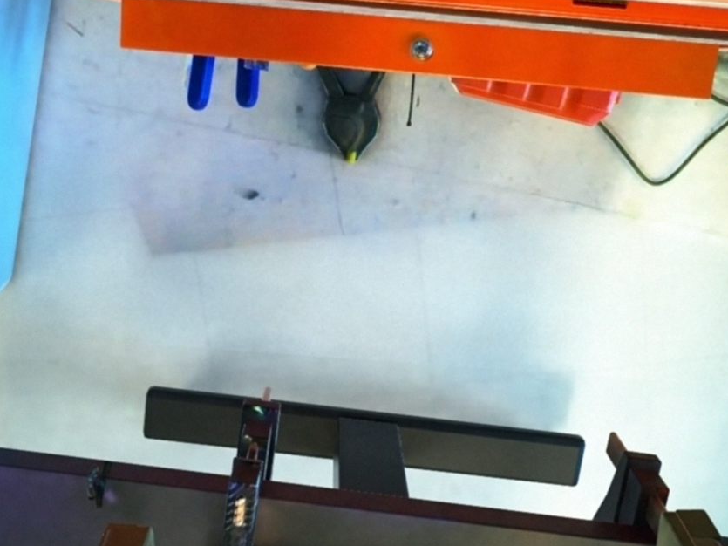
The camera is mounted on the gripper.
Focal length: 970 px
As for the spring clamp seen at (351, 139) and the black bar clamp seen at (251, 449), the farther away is the spring clamp.
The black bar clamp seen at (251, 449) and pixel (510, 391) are 2.7 feet apart.
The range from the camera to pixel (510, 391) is 4.5 feet.
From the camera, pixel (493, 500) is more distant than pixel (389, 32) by 1.8 feet.
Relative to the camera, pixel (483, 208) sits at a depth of 4.3 feet.
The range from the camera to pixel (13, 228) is 4.2 feet.
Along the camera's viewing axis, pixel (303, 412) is 4.2 feet out.
